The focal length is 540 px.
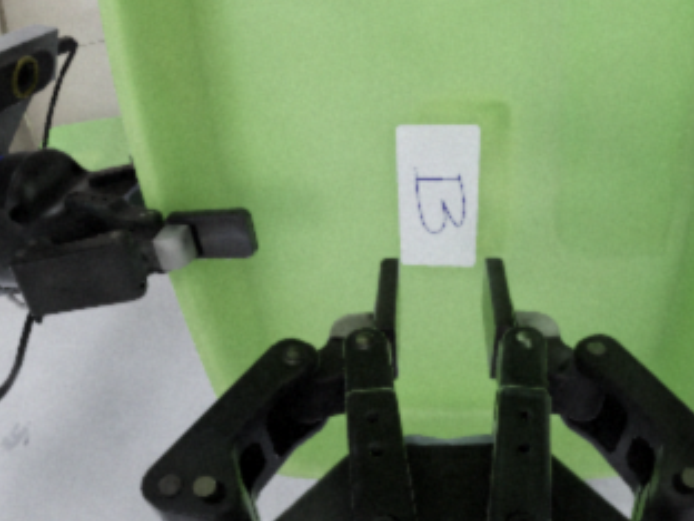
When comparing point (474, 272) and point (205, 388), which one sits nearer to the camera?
point (474, 272)

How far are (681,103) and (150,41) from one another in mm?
231

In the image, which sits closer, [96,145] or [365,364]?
[365,364]

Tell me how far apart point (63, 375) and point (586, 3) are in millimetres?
640

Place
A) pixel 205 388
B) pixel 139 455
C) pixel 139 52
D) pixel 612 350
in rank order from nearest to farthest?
pixel 612 350 < pixel 139 52 < pixel 139 455 < pixel 205 388

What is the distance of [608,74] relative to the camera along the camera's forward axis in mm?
200

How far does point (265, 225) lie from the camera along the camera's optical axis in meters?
0.276

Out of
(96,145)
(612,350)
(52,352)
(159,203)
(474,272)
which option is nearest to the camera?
(612,350)

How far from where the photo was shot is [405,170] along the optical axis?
0.242 metres

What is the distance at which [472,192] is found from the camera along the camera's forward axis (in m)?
0.242

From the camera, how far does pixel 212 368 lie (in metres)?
0.277

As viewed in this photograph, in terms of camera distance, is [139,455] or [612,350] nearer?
[612,350]

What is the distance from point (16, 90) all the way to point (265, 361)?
0.774 feet

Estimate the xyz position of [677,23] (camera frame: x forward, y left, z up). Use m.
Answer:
(0.181, -0.136, 0.100)

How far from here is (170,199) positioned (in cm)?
23.1

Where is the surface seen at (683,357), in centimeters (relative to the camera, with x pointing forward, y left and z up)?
(24.9, -18.0, -5.6)

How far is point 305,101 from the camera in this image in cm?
23.5

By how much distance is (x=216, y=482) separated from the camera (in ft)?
0.355

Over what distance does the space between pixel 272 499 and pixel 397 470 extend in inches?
14.32

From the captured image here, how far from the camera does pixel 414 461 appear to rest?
4.33 inches

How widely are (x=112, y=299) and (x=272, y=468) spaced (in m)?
0.116

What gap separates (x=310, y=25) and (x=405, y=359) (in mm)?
190

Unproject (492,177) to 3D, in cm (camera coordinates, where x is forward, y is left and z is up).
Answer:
(23.8, -6.6, 3.8)
